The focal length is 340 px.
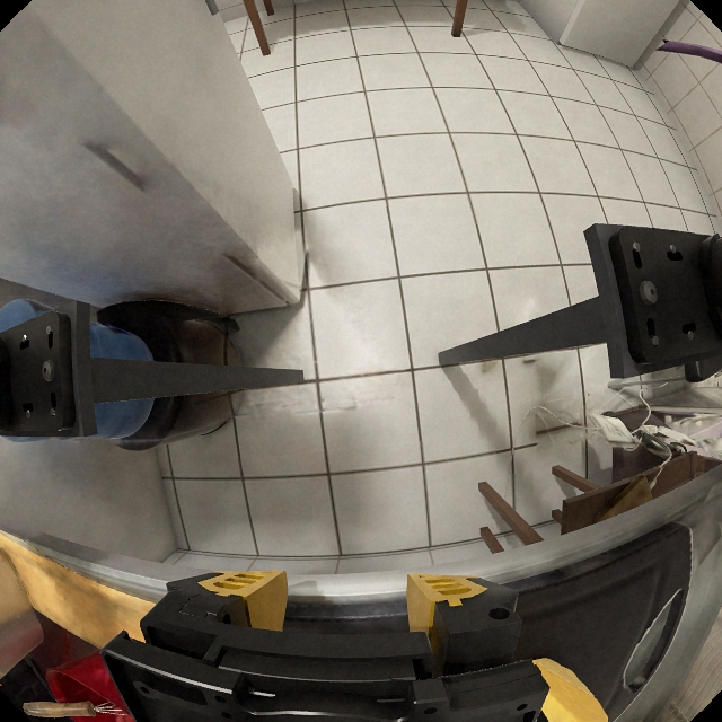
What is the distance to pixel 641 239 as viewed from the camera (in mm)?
122

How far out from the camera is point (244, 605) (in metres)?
0.078

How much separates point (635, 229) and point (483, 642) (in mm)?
187

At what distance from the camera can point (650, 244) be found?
0.399ft

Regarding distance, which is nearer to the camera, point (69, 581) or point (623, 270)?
point (623, 270)

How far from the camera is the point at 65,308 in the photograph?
0.484ft

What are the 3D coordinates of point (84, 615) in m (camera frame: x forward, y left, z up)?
(0.149, 0.225, -0.207)

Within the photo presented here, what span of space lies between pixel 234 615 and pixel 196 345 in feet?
3.038

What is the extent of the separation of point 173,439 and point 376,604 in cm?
89.1

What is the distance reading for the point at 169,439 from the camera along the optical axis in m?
0.811

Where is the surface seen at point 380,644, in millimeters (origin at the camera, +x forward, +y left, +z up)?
(55, -4, -61)

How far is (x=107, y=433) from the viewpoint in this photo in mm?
629

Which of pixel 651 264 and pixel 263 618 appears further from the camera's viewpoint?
pixel 651 264

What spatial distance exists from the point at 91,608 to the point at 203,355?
815 millimetres

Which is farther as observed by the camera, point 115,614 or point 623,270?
point 115,614

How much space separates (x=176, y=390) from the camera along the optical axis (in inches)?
14.94

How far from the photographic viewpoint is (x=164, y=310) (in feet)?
2.599
